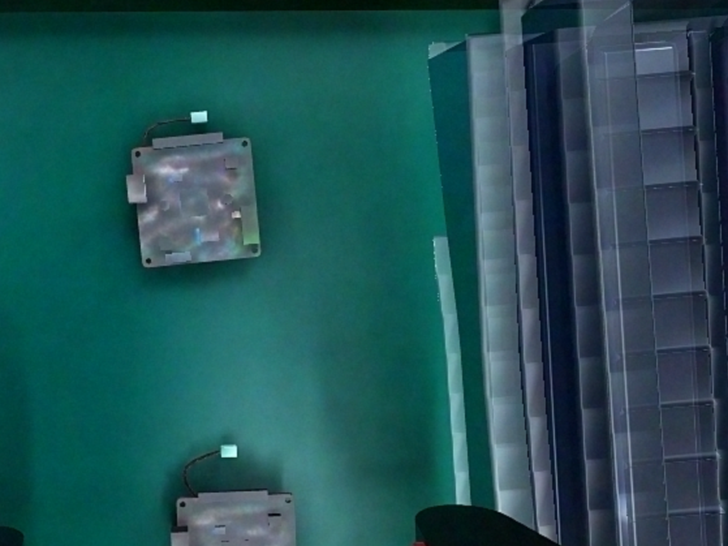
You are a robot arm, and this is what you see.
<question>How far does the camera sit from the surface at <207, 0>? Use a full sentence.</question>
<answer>From where the picture was taken, the surface at <207, 0> is about 0.218 m away.</answer>
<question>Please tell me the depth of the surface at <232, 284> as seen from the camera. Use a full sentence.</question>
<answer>The estimated depth of the surface at <232, 284> from the camera is 0.231 m.</answer>
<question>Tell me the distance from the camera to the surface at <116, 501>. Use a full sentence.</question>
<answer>The camera sees the surface at <116, 501> at a depth of 0.222 m.</answer>
